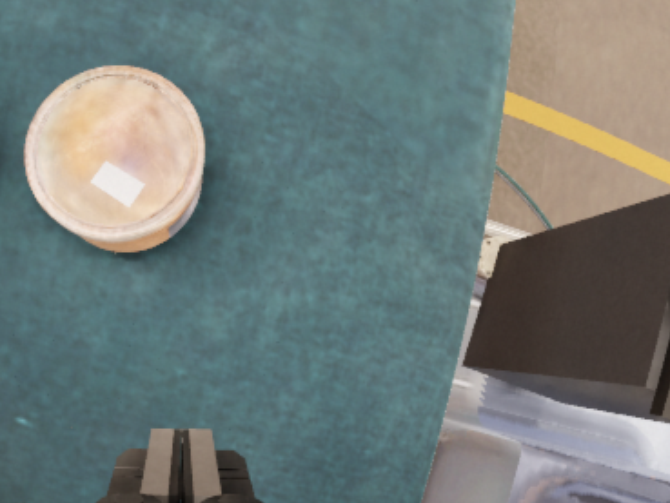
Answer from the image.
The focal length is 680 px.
Prompt: Tell me the distance between the camera and the spot at pixel (507, 329).
[A] 1.040 m [B] 0.658 m [C] 2.596 m [D] 1.643 m
Response: [B] 0.658 m

Prompt: How far from the camera would you say the spot at pixel (669, 371) is?
[A] 0.410 m [B] 0.052 m [C] 0.104 m [D] 0.206 m
Response: [A] 0.410 m

Prompt: Where along the depth axis is the spot at pixel (149, 469), counting from the camera?
[A] 0.240 m [B] 0.121 m [C] 0.170 m [D] 0.086 m
Response: [B] 0.121 m

Prompt: Please report the distance between the lens and the spot at pixel (647, 449).
[A] 1.588 m [B] 0.799 m
Response: [B] 0.799 m

